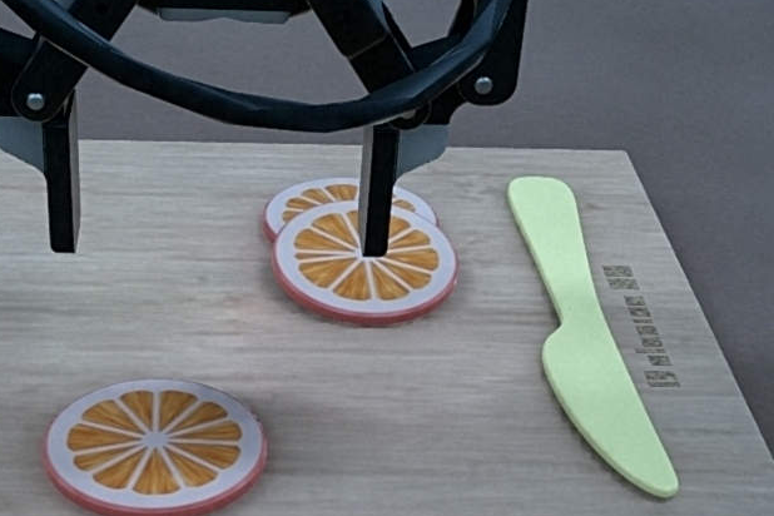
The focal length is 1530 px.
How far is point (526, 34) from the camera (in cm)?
70.6
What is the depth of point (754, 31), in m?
0.720
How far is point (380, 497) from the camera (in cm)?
39.1
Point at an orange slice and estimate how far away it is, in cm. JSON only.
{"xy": [325, 236], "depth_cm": 48.3}
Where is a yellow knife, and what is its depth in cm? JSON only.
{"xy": [623, 422], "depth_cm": 41.6}
